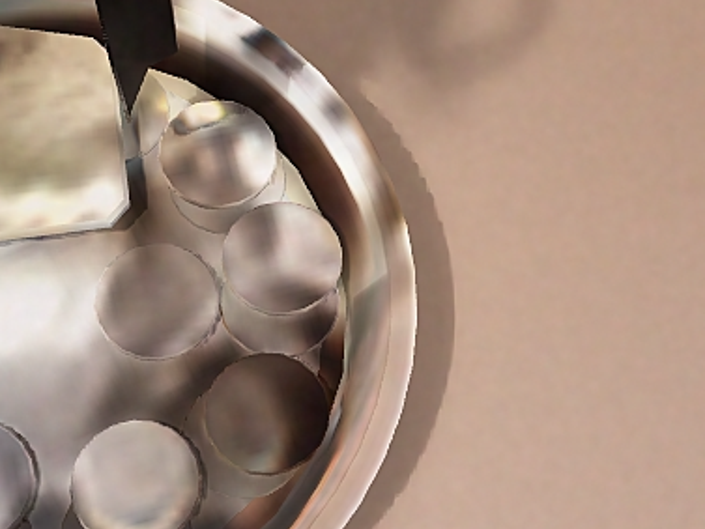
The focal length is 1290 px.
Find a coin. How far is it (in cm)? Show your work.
Pixel: (156, 301)
Edges: (93, 301), (218, 301)
Span in pixels = 218 - 93 = 125 px
Actual span ~ 2.5 cm
Distance = focal length * actual span / span in pixels = 1290 * 2.5 / 125 = 25.8 cm
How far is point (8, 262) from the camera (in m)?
0.264
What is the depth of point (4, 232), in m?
0.256
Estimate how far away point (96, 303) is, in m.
0.260
